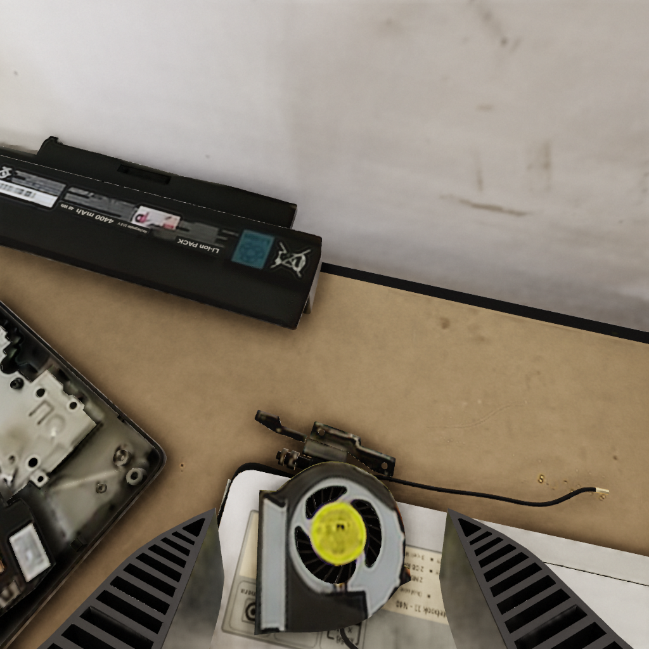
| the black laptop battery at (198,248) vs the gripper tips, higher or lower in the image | Higher. |
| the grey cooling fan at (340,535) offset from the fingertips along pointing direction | 1.9 cm. |
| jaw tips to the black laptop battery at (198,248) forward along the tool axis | 9.1 cm. |
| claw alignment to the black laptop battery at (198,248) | Left by 5.5 cm; up by 5.8 cm. |
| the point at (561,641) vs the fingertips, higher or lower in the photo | Lower. |
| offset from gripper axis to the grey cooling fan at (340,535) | Right by 0.3 cm; down by 2.2 cm. |
